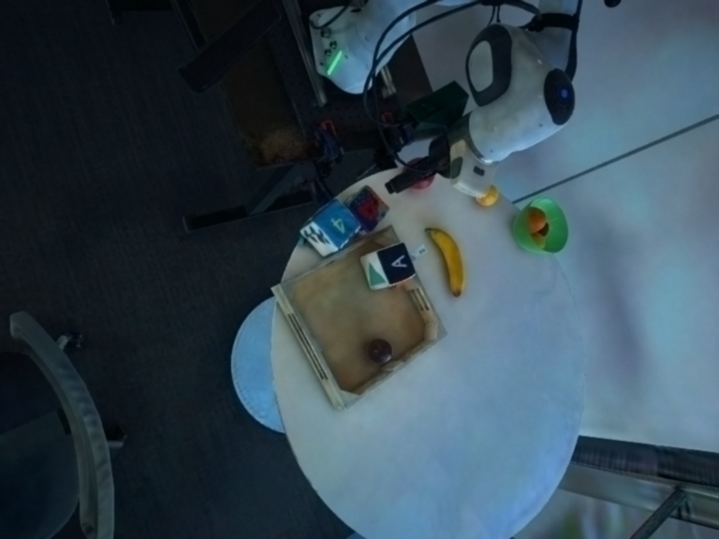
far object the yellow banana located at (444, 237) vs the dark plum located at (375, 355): The yellow banana.
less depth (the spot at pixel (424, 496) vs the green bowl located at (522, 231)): The spot at pixel (424, 496).
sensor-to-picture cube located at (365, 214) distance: 1011 millimeters.
